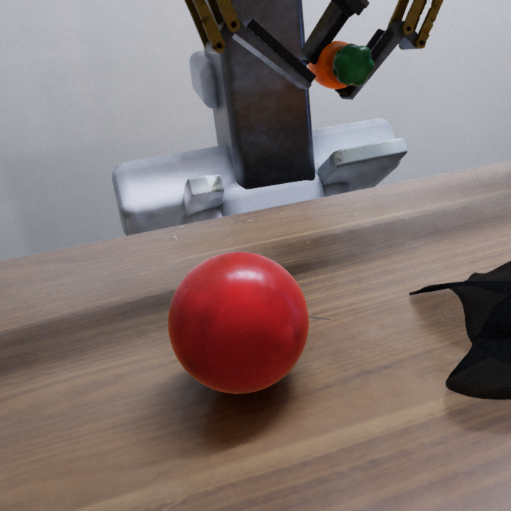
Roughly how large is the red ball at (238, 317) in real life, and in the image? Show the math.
True span ≈ 7.4 cm
Edges: (238, 252), (238, 393)
Apparent span = 393 − 252 = 141 px
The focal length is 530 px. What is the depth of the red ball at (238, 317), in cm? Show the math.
Depth = focal length × true span ÷ apparent span = 530 × 7.4 ÷ 141 = 27.8 cm
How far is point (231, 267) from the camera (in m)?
0.27
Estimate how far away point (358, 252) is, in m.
0.47
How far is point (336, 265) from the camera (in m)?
0.45
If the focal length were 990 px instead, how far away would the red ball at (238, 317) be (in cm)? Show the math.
Depth = focal length × true span ÷ apparent span = 990 × 7.4 ÷ 141 = 52.0 cm
